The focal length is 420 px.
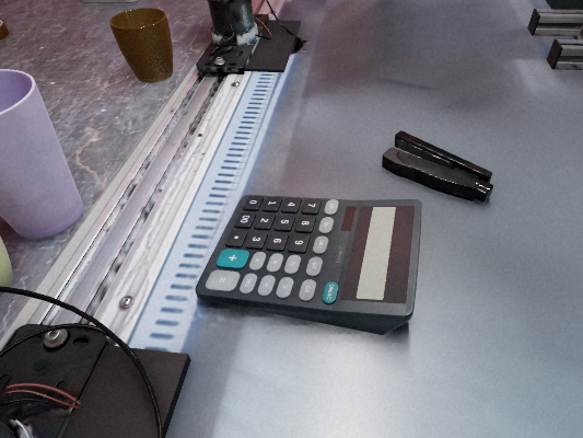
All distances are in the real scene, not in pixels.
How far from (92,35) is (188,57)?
20.9 centimetres

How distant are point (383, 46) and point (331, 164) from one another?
0.302 metres

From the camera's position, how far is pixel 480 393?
0.269 metres

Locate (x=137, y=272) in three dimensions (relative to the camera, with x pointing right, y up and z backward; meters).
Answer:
(-0.129, -0.044, -0.358)

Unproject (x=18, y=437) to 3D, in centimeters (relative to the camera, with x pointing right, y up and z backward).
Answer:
(-15.4, -12.3, -24.4)

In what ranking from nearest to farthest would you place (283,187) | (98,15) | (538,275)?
(538,275) → (283,187) → (98,15)

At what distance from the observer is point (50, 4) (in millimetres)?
847

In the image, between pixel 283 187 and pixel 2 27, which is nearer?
pixel 283 187

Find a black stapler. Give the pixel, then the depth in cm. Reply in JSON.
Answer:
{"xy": [396, 159], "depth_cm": 41.7}

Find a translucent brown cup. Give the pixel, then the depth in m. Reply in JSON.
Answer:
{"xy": [150, 52], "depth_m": 0.560}

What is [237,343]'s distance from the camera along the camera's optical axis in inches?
12.04

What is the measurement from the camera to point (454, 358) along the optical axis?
287 millimetres

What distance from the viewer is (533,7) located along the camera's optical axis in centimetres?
72.4

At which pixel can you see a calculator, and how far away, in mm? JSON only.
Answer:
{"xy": [364, 269], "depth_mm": 307}

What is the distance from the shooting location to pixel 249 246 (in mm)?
344

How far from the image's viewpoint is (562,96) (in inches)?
20.27

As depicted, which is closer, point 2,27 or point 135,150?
point 135,150

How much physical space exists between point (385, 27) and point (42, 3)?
679 millimetres

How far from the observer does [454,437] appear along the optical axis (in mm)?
252

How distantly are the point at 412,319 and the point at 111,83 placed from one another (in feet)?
1.726
